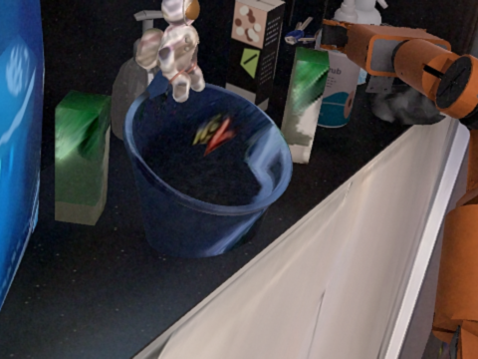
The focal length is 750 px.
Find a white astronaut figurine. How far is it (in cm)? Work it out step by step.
Pixel: (178, 49)
Endpoints: (136, 53), (198, 49)
Apparent span = sqrt((198 - 136)**2 + (53 - 49)**2) = 62 px
Physical span ~ 6.0 cm
Depth = focal length * physical span / apparent span = 750 * 6.0 / 62 = 72.6 cm
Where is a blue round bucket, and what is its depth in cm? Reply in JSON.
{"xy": [175, 148], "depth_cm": 80.4}
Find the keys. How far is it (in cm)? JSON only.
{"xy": [296, 36], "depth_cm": 124.3}
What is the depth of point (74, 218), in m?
0.783
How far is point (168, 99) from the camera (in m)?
0.773
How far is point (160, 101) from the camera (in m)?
0.765
